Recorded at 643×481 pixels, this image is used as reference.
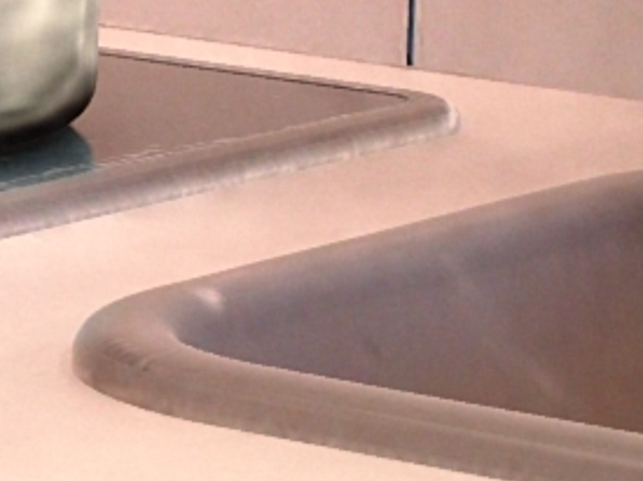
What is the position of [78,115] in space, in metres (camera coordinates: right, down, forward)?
(-0.037, -0.019, 0.852)

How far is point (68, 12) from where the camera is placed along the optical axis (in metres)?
0.84

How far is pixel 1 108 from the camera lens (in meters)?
0.83

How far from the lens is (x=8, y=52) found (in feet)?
2.72

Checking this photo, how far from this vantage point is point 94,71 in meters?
0.86

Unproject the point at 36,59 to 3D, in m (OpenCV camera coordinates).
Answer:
(-0.042, -0.027, 0.833)

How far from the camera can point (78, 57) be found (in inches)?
33.27

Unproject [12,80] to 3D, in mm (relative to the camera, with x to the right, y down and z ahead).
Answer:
(-46, -24, 830)

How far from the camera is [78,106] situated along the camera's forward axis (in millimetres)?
848

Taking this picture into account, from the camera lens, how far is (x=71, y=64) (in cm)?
84.3

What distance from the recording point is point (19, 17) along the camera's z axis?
2.719 ft

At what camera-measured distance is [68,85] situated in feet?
2.77
